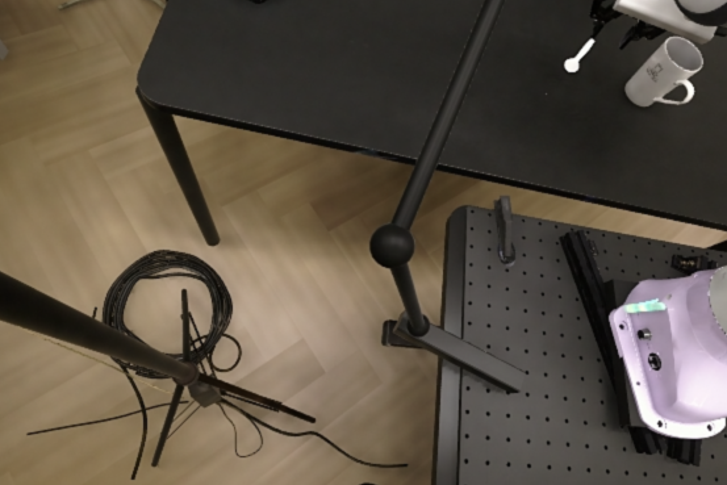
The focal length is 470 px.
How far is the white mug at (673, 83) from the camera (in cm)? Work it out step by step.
Physical size ≈ 11.1 cm
Edges: (648, 59), (689, 99)
Size in the image = sqrt((689 - 648)^2 + (99 - 59)^2) = 57 px
Distance from the camera = focal length * physical size / size in the image = 470 * 11.1 / 57 = 91.5 cm
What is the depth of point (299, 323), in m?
1.38
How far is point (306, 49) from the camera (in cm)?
84.7
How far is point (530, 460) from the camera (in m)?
0.64
